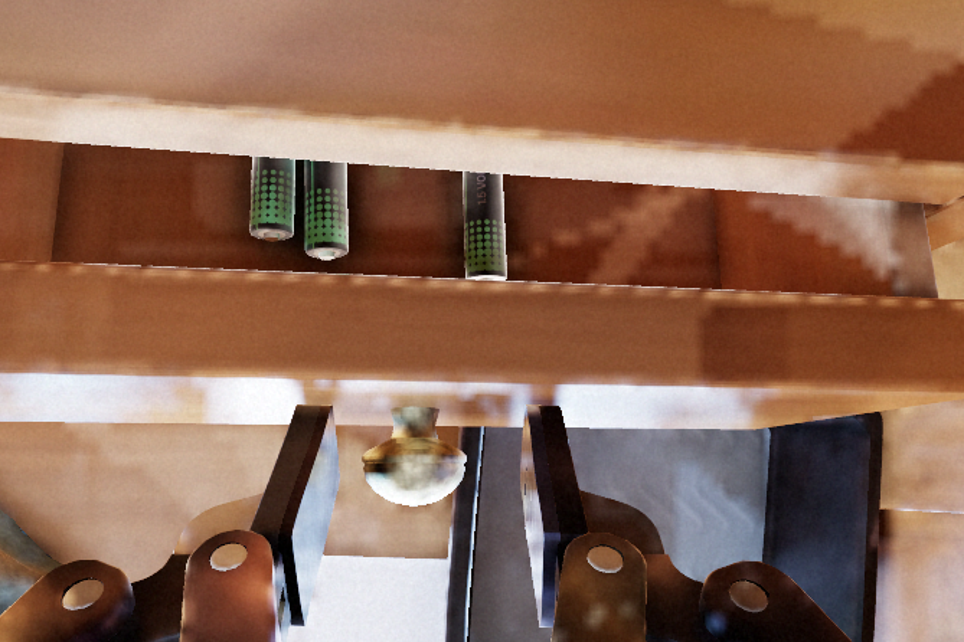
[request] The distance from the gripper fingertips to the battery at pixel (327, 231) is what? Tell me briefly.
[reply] About 6.0 cm.
